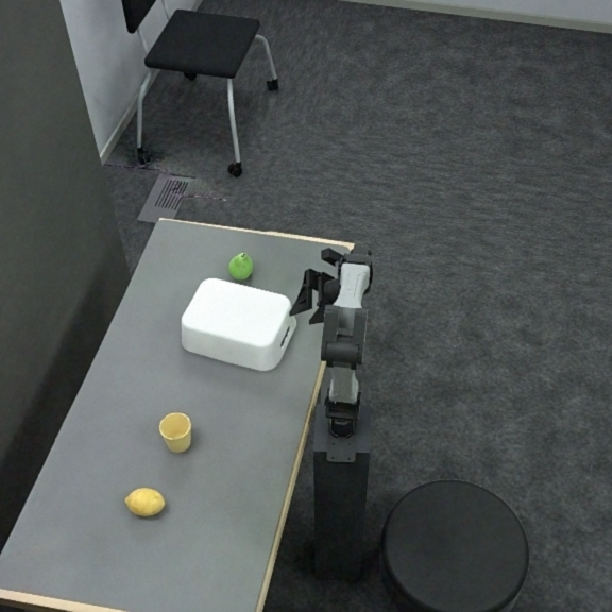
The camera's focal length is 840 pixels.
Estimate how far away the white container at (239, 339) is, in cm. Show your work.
Actual size ≈ 29.0 cm
Opposite edges: (185, 311), (290, 337)
Size in the image = √((290 − 185)² + (337 − 311)²) = 108 px
Distance = focal length × actual size / size in the image = 840 × 29.0 / 108 = 225.6 cm
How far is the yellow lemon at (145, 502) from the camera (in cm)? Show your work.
Actual size ≈ 7.2 cm
Opposite edges: (133, 490), (156, 513)
Size in the image = √((156 − 133)² + (513 − 490)²) = 33 px
Distance = focal length × actual size / size in the image = 840 × 7.2 / 33 = 183.3 cm
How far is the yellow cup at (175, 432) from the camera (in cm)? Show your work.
Actual size ≈ 9.2 cm
Opposite edges: (175, 413), (175, 451)
Size in the image = 451 − 413 = 38 px
Distance = focal length × actual size / size in the image = 840 × 9.2 / 38 = 203.4 cm
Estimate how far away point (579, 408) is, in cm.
311.8
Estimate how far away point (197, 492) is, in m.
2.00
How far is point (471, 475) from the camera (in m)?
2.93
